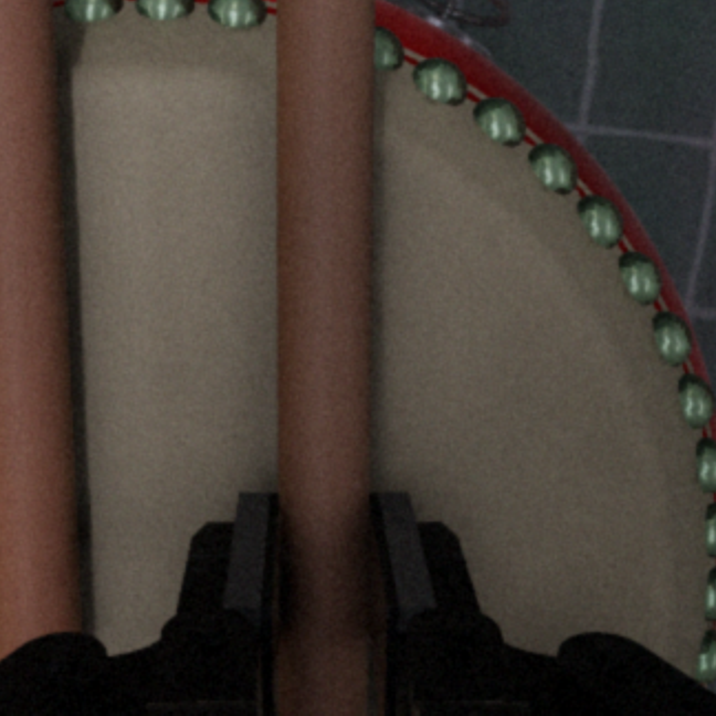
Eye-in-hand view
Input: Up-down offset from the TCP line to the wooden drumstick at (18, 177), per the wrist camera?
Output: 61 millimeters up
Input: You're trying to reach the wooden drumstick at (18, 177). Move left or right?
Output: left
Input: How much approach distance remains between the fingertips and the wooden drumstick at (18, 177)?
Output: roughly 14 millimeters
